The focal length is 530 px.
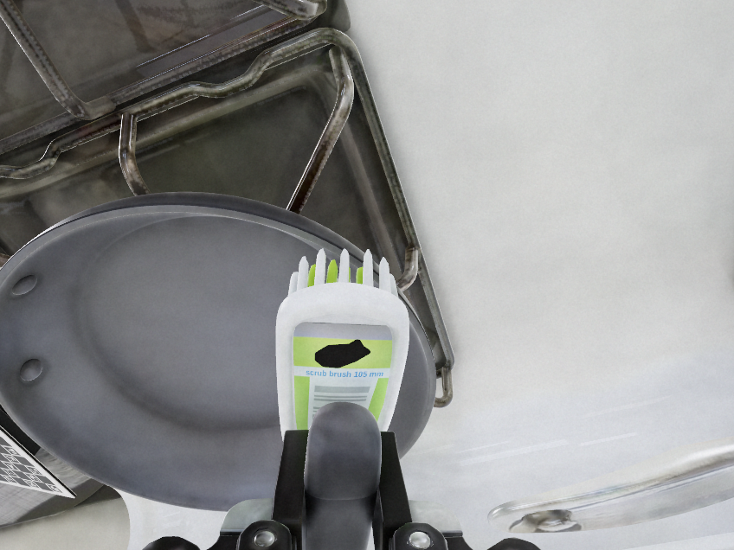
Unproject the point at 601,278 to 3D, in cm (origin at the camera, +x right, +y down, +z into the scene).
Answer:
(13.7, 0.3, 32.3)

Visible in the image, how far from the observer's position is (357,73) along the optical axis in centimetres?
23.5

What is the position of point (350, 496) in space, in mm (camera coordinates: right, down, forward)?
(-4, 55, 127)

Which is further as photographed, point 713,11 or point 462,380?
point 462,380

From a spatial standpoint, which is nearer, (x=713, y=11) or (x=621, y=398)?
(x=713, y=11)

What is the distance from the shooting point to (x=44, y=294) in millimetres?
235

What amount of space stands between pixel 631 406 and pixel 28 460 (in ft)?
1.962

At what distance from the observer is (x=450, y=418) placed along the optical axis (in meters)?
0.390

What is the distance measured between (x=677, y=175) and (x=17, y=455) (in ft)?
2.157

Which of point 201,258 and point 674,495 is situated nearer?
point 674,495

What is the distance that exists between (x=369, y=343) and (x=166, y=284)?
142 millimetres

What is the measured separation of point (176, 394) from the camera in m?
0.299

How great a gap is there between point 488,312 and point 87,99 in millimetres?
249

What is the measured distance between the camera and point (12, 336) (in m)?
0.233

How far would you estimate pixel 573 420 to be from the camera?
379 millimetres

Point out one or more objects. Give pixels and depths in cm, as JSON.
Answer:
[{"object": "white green brush", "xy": [350, 393], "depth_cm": 16.1}, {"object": "burner grate", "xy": [355, 59], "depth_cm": 23.2}]

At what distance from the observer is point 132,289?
252 millimetres

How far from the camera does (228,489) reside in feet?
1.015
